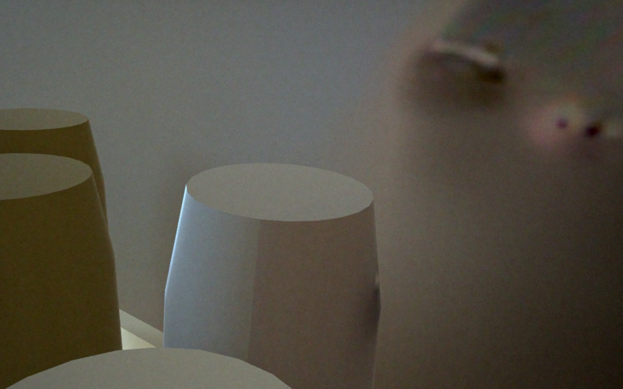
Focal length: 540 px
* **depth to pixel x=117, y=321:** 23.1 cm
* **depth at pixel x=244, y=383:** 10.0 cm
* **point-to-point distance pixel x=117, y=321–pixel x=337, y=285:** 11.7 cm
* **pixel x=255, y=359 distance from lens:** 15.9 cm
